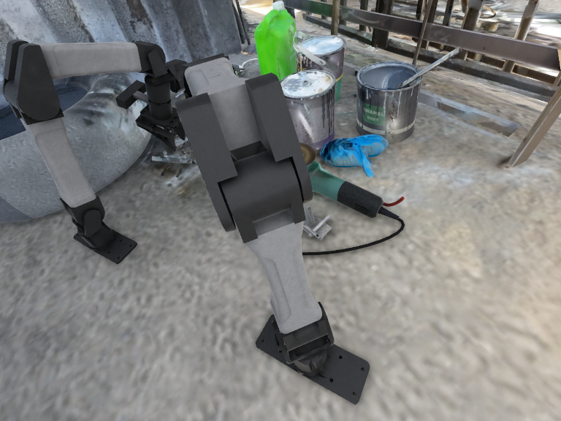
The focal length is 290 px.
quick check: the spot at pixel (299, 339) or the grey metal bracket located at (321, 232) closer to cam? spot at pixel (299, 339)
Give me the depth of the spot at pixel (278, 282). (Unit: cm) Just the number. 33.9
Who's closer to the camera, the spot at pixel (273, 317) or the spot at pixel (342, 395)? spot at pixel (342, 395)
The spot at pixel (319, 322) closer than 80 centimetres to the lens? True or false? True.
